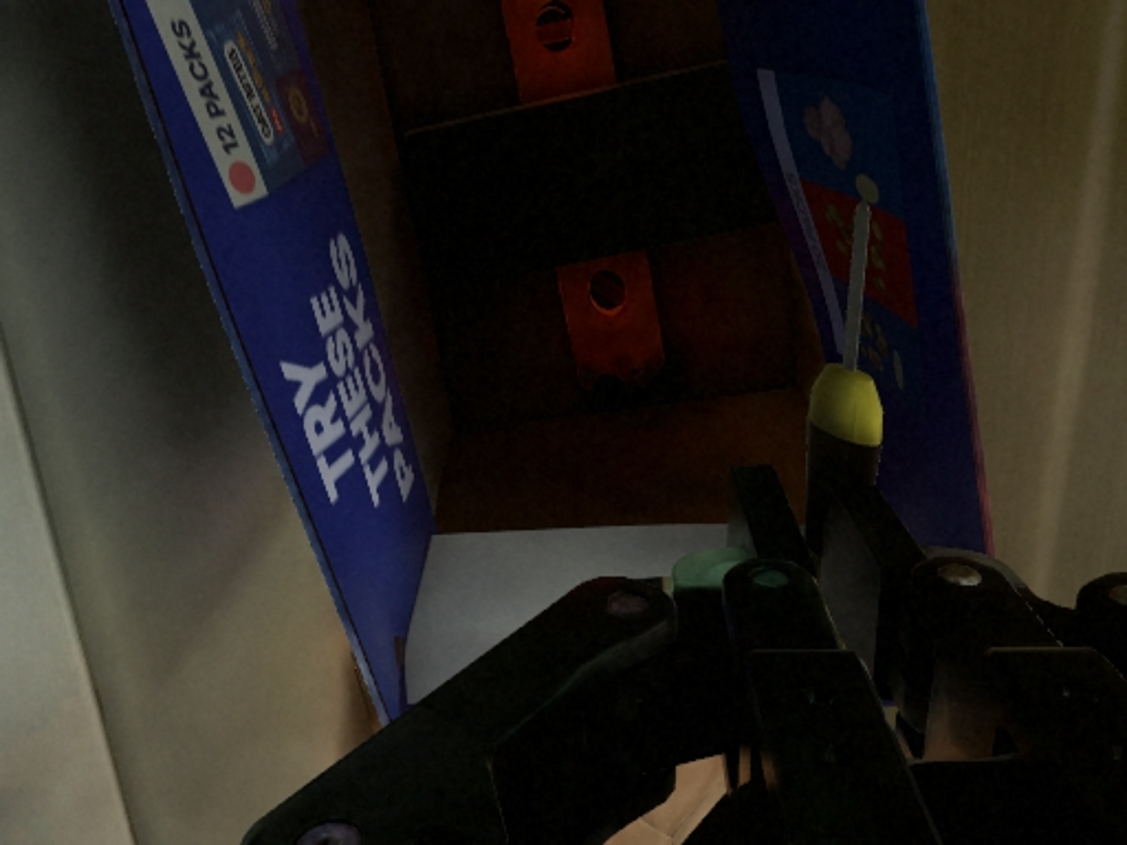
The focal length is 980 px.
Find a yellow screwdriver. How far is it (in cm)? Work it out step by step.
Position in the image: (835, 441)
Opposite edges: (812, 389), (877, 392)
Apparent size = √((877 - 812)² + (392 - 389)²) = 65 px
Physical size ≈ 1.1 cm
Depth = focal length × physical size / apparent size = 980 × 1.1 / 65 = 16.6 cm
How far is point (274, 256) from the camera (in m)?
0.23
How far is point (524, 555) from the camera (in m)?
0.30
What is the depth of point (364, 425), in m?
0.27
